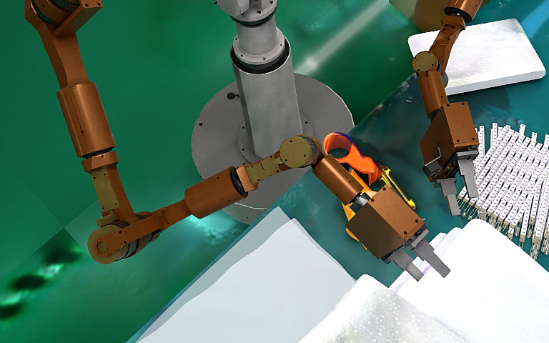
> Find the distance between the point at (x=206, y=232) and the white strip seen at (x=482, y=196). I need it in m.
Just about 1.13 meters.
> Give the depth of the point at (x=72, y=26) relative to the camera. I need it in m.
Estimated at 0.92 meters.
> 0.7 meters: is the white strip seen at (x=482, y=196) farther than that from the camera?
Yes.
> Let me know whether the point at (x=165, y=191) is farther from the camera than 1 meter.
Yes.
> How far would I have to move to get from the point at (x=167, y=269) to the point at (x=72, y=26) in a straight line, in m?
I'd say 1.28 meters.
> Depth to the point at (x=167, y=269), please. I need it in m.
That's 2.07 meters.
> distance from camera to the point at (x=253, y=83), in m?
About 1.53 meters.
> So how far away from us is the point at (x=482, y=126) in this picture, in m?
It's roughly 1.35 meters from the lens.
